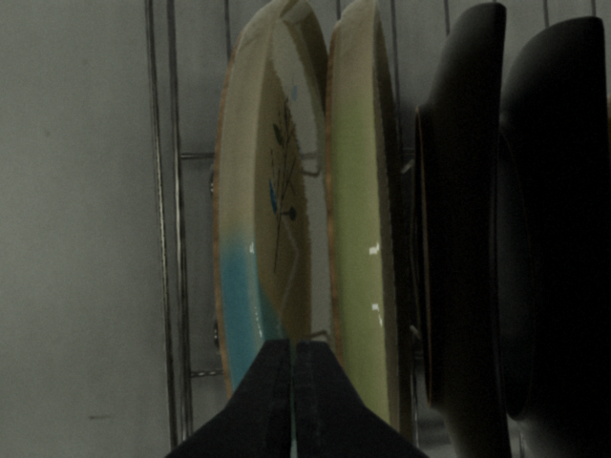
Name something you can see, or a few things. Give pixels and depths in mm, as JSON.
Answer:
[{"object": "beige green plate", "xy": [367, 194], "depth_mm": 234}, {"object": "dark plate", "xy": [457, 131], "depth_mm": 271}, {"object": "wire dish rack", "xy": [175, 115], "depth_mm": 376}]

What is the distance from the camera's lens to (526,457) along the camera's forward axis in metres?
0.467

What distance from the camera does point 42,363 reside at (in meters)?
0.412

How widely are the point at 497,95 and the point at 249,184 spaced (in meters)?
0.085

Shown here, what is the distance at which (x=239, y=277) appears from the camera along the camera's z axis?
0.230 metres

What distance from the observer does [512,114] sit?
0.327 m

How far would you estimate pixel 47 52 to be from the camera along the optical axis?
42.0cm

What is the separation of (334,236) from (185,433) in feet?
0.562

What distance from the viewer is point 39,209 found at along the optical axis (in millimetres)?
415

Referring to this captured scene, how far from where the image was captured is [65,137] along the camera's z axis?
420mm

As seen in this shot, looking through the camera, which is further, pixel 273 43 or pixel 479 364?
pixel 273 43

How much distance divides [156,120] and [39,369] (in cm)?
16.6

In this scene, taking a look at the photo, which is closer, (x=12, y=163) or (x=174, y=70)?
(x=174, y=70)

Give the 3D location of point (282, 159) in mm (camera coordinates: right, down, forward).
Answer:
(-9, -25, 297)

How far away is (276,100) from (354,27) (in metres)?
0.041

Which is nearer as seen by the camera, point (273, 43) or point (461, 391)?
point (461, 391)

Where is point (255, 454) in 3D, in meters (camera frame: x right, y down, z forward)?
(-0.006, 0.026, 0.092)

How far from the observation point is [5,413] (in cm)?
40.7
